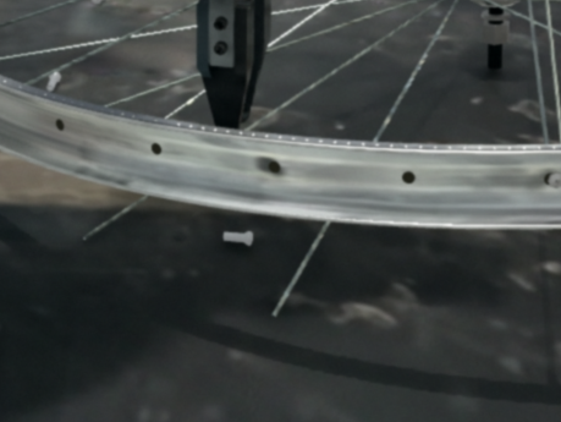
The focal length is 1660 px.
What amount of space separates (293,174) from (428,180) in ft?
0.162

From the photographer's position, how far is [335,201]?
1.969ft

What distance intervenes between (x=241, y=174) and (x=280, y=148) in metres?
0.022

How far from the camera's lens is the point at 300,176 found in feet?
1.984

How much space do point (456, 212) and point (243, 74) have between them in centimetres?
10.9

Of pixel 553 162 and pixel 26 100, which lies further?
pixel 26 100

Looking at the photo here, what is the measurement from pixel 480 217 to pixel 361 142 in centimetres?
5.0

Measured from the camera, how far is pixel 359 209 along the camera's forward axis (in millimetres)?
598

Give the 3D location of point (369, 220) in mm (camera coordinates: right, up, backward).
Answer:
(32, -3, -592)

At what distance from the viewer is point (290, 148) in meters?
0.598

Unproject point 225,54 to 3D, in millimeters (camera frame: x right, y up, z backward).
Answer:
(-21, 61, -644)

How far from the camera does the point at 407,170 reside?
0.592 meters

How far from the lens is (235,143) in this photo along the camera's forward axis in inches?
23.86

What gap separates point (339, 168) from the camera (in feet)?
1.963

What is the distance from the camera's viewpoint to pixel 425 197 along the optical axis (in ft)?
1.946

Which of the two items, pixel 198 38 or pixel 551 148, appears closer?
pixel 551 148

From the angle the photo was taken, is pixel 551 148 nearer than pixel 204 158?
Yes
